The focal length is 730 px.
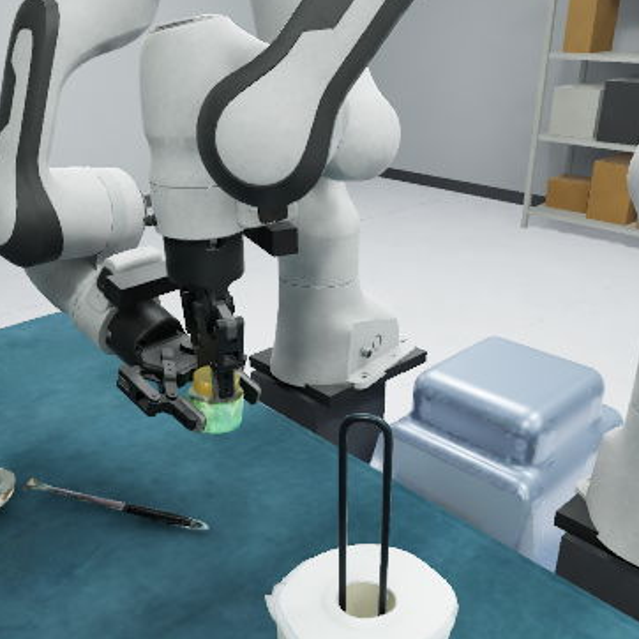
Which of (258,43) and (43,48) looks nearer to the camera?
(258,43)

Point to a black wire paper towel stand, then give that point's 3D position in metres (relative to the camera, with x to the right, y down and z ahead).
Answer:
[343, 544], at (0.016, 0.152, 0.487)

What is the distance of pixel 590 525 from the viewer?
72.5cm

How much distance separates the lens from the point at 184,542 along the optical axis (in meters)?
0.72

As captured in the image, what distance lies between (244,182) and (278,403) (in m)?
0.55

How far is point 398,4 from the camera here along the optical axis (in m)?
0.50

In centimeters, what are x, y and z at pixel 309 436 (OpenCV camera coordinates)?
(-1.2, 14.6, 90.2)

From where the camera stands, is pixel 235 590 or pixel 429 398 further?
pixel 429 398

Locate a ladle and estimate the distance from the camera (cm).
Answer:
(0, 482), 78.5 cm

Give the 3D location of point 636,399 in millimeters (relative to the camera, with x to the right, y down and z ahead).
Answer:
(288, 74, 671)

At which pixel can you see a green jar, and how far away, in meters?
[219, 413], 0.739 meters

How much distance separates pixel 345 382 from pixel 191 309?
1.074ft

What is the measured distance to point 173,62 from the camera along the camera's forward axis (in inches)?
23.46

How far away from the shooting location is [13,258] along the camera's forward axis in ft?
2.43

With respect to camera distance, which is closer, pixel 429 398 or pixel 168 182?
pixel 168 182

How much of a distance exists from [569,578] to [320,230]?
0.49 meters

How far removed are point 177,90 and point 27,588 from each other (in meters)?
0.46

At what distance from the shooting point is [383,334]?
1.06 meters

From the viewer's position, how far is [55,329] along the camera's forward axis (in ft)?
3.95

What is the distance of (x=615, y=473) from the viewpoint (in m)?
0.70
